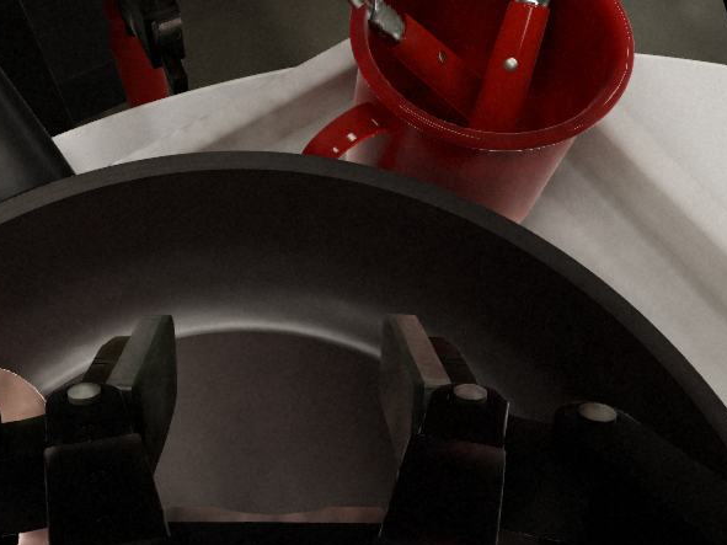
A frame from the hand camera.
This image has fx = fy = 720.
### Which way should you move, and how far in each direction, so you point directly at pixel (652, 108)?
right 16.7cm; up 3.7cm

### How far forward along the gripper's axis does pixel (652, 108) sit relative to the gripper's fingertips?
18.1cm

